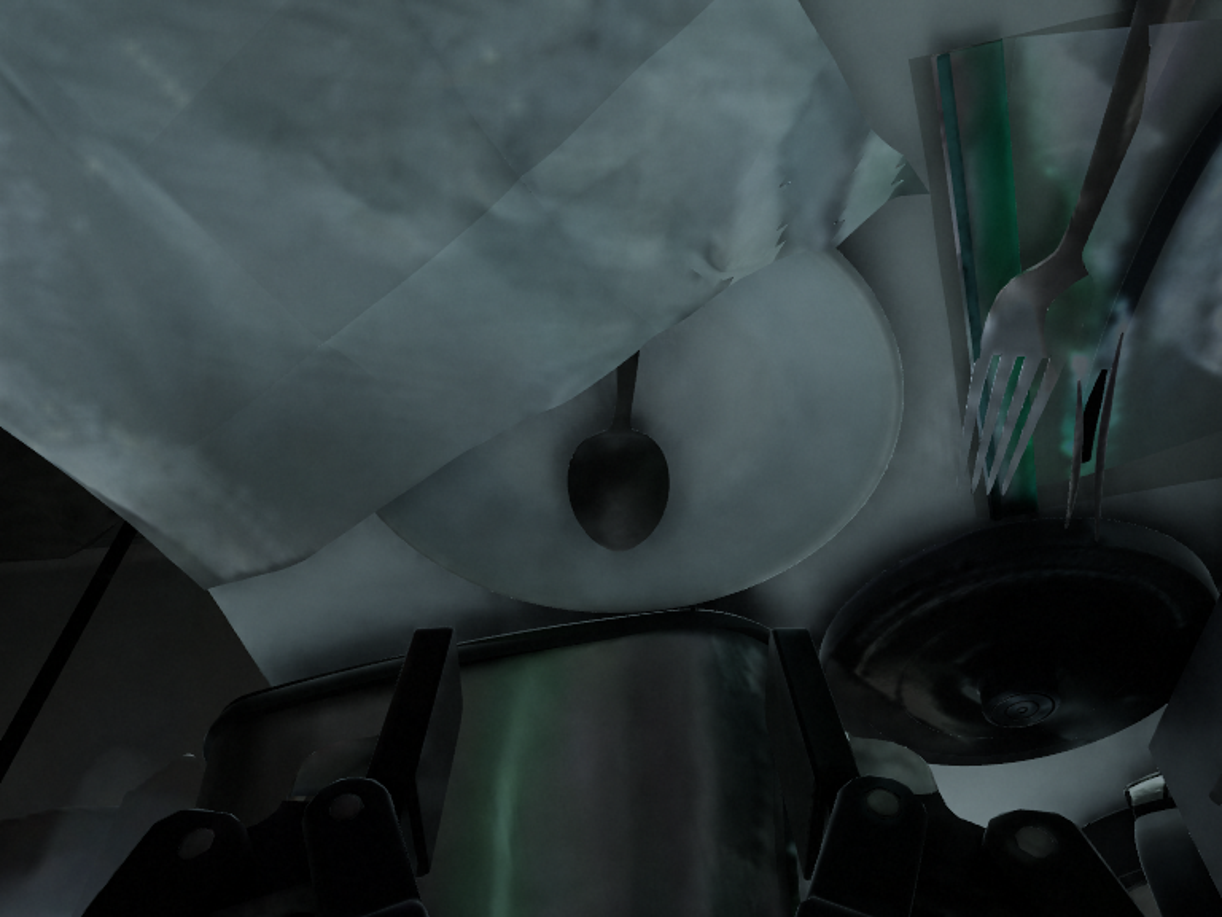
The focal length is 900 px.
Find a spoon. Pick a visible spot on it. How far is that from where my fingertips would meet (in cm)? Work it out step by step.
Where the fingertips would meet: at (612, 654), depth ≈ 17.2 cm
Spoon: at (616, 475), depth ≈ 30.2 cm
Forward = object depth - fingertip depth = 30.2 - 17.2 = 13.0 cm
Right of the fingertips ≈ 0.2 cm
Down from the fingertips ≈ -3.2 cm
Distance = sqrt(forward^2 + right^2 + down^2) = sqrt(13.0^2 + 0.2^2 + (-3.2)^2) = 13.4 cm
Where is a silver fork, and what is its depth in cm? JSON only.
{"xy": [1030, 301], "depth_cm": 25.9}
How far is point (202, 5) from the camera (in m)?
0.199
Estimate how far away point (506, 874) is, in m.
0.279
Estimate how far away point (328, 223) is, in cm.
21.9
